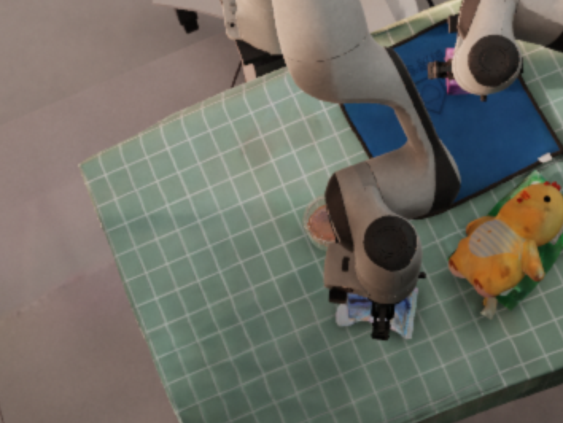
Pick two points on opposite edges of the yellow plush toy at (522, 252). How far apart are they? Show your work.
Actual span ≈ 12.4 cm
Edge pixels: (495, 216), (542, 278)
Span in pixels = sqrt((542 - 495)^2 + (278 - 216)^2) = 78 px
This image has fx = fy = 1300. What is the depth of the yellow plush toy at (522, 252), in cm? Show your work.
Depth = focal length * actual span / span in pixels = 1300 * 12.4 / 78 = 206.7 cm
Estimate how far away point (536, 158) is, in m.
2.12
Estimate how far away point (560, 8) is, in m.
1.77
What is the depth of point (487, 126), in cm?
214.6
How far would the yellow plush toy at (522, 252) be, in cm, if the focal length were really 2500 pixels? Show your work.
Depth = focal length * actual span / span in pixels = 2500 * 12.4 / 78 = 397.4 cm
